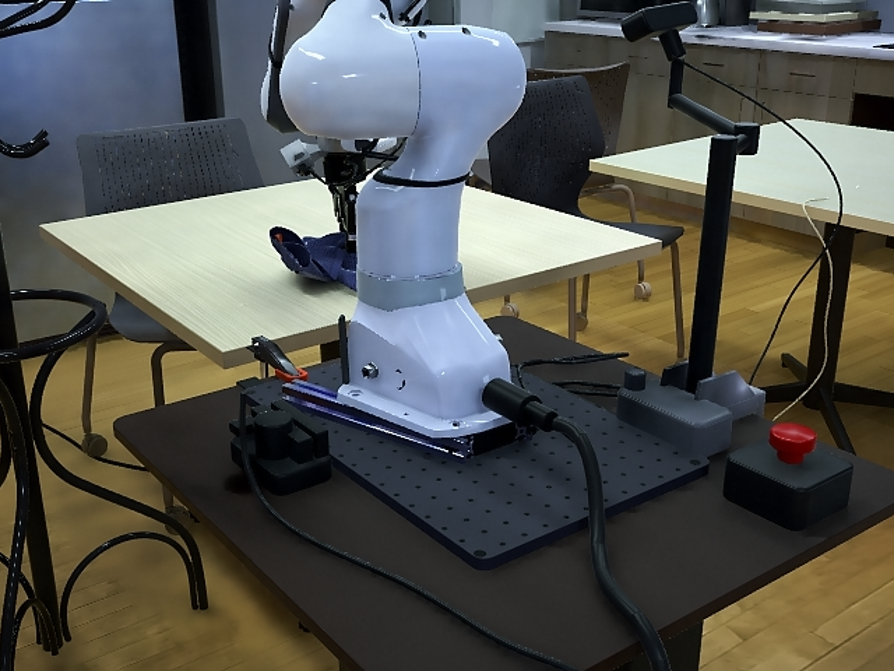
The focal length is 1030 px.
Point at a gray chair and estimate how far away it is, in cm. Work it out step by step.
Location: (243, 148)
Opposite edges: (82, 175), (252, 153)
Size in pixels = sqrt((252 - 82)^2 + (175 - 153)^2) = 171 px
True size: about 42.5 cm
Distance = focal length * true size / size in pixels = 1030 * 42.5 / 171 = 256.0 cm
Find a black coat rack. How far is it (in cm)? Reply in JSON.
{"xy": [55, 626], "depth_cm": 186.7}
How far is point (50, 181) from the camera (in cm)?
315.0
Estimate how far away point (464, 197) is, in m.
2.301
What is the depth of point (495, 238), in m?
1.991
